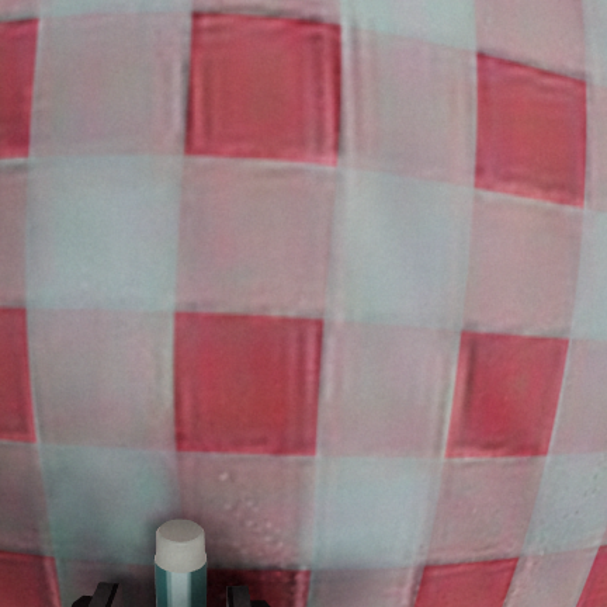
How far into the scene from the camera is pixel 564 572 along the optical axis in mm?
180

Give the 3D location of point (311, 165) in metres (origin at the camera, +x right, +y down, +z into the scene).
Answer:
(0.002, -0.036, 0.140)

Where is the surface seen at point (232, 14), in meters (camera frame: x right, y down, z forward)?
(-0.016, -0.076, 0.130)

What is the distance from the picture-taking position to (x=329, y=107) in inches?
5.44

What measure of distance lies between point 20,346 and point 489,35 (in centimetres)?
16.0

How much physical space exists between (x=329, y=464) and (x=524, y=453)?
0.066 m

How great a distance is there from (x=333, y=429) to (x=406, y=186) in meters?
0.070

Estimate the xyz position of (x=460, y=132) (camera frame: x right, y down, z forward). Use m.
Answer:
(0.045, -0.047, 0.145)

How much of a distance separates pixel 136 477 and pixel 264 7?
5.34 inches

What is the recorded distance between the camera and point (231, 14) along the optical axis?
5.12 inches

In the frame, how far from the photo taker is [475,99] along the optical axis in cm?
14.4

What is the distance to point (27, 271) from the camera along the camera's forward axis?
5.25 inches

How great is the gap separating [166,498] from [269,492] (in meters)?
0.030

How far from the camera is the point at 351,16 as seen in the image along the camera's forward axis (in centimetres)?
13.5

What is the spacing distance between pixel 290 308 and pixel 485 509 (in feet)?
0.313

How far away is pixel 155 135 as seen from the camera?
133mm

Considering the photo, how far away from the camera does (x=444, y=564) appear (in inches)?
6.68

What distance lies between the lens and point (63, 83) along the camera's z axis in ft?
0.414
